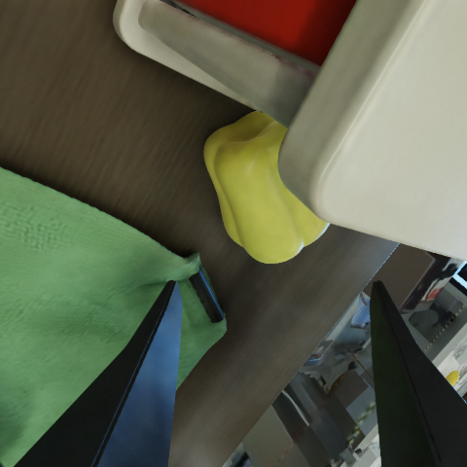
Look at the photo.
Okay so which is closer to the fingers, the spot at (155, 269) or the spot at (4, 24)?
the spot at (155, 269)
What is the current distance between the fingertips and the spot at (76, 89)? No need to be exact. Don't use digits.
nine centimetres
